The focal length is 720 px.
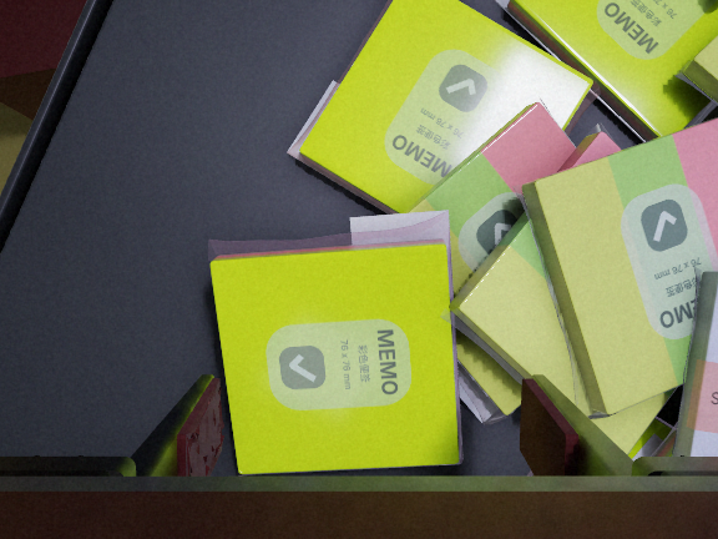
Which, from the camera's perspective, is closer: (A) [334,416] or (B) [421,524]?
(B) [421,524]

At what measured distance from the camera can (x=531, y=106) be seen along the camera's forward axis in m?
0.244

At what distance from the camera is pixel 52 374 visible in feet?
0.876

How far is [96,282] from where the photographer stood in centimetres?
26.9

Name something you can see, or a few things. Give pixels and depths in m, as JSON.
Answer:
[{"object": "pink green yellow note packet", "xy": [612, 295], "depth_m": 0.228}]

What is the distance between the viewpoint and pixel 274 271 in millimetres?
235

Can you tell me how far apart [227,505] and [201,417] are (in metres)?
0.073

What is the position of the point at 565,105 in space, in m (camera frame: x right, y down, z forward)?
(0.074, -0.059, 0.259)

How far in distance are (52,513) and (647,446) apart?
0.208 m

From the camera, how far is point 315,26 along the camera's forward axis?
273 mm

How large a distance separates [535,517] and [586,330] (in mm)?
132

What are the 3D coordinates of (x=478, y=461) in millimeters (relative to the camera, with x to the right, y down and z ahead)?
(43, 69, 263)

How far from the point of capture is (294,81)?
10.71 inches

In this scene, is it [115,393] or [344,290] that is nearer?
[344,290]

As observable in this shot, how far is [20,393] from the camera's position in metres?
0.267

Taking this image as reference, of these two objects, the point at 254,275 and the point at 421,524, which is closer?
the point at 421,524

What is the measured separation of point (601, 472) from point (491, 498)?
4.9cm

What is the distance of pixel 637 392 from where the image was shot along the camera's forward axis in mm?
230
